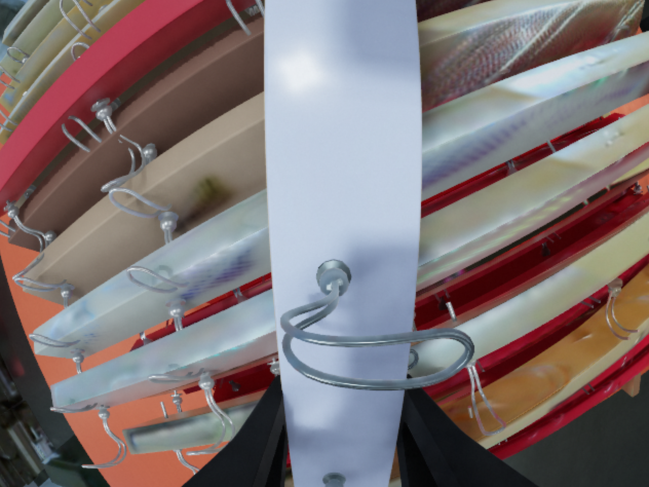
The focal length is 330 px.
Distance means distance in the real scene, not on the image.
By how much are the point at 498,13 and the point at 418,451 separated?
0.505 ft

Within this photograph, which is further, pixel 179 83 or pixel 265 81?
pixel 179 83

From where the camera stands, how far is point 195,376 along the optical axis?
0.119 meters

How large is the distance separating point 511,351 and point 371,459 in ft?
0.503

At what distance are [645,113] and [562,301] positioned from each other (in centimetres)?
9.6

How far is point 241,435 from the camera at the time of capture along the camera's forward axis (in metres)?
0.063

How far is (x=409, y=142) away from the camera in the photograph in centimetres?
6.7

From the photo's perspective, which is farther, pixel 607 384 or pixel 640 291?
pixel 607 384

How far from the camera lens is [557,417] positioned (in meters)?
0.234

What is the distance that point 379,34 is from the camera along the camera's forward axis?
61 millimetres

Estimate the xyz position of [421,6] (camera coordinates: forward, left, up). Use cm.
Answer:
(10.9, -4.0, 9.7)

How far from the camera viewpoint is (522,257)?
8.02 inches

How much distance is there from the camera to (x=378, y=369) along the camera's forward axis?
82mm

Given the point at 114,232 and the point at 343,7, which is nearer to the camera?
the point at 343,7

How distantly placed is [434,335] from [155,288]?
0.347 feet

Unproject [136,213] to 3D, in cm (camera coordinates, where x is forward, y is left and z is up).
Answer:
(11.2, 7.1, 1.1)

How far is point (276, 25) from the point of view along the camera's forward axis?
61mm
